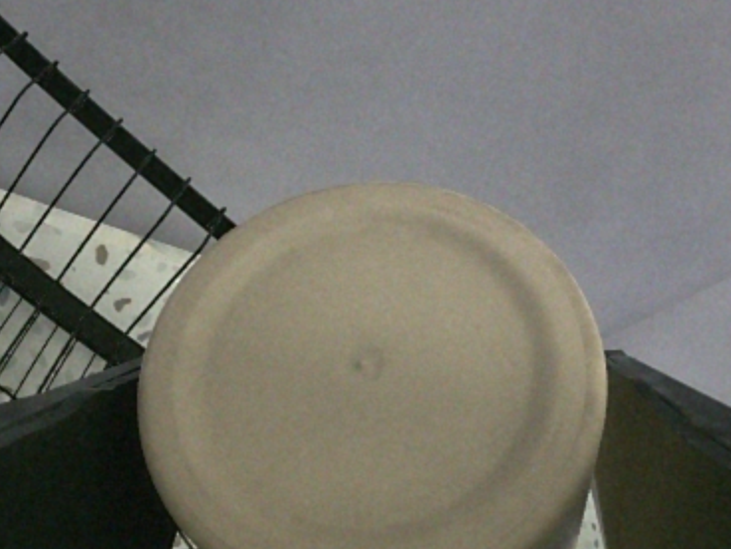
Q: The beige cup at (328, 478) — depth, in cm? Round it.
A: 7 centimeters.
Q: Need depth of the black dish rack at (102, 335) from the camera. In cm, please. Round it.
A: 46 centimeters.
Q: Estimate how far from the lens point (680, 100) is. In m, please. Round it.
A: 0.50 meters.
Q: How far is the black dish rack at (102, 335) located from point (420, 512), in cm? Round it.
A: 45 centimeters.
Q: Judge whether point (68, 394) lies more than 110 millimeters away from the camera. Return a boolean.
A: False
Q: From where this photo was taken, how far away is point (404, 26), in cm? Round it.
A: 42 centimeters.
